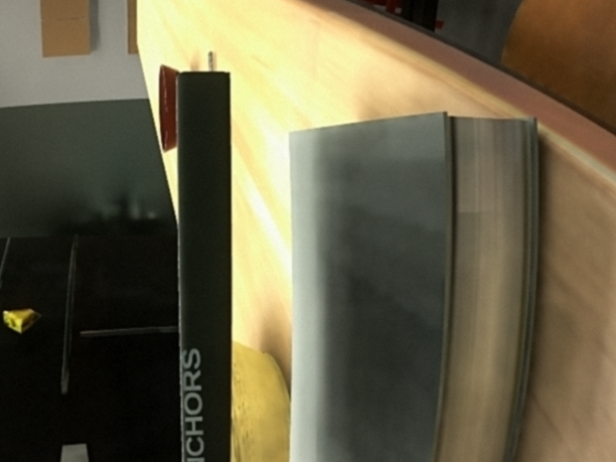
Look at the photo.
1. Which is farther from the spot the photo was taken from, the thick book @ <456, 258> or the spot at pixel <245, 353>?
The spot at pixel <245, 353>.
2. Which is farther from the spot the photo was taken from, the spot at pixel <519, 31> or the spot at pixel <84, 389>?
The spot at pixel <84, 389>.
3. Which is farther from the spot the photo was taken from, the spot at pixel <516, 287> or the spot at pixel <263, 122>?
The spot at pixel <263, 122>.
